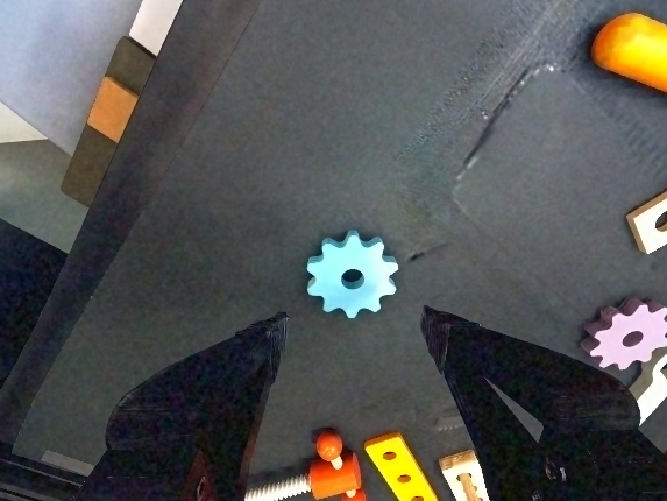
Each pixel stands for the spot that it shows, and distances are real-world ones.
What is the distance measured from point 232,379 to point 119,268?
140mm

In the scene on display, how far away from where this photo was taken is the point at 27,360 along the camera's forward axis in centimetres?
21.1

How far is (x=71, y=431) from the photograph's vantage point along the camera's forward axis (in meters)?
0.239

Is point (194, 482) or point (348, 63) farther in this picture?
point (348, 63)

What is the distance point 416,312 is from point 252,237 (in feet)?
0.373

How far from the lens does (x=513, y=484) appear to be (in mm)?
88

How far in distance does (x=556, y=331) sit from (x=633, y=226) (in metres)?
0.080

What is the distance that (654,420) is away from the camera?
9.48 inches

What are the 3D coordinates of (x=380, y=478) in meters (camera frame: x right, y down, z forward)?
(0.042, 0.204, 0.269)

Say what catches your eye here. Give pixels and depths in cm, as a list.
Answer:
- orange screwdriver [631,47]: 12.0 cm
- blue gear [336,289]: 17.7 cm
- lilac gear [641,332]: 19.1 cm

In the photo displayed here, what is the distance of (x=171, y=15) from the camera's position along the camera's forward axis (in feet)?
0.944

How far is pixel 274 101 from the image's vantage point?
0.478ft

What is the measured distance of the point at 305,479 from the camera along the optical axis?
24.4 cm

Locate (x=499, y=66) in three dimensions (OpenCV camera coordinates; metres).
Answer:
(0.078, -0.086, 0.139)

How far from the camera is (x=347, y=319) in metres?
0.198

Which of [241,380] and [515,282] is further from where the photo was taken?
[515,282]

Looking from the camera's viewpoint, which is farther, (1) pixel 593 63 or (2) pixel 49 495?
(2) pixel 49 495

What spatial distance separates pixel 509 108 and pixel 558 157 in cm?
3.9
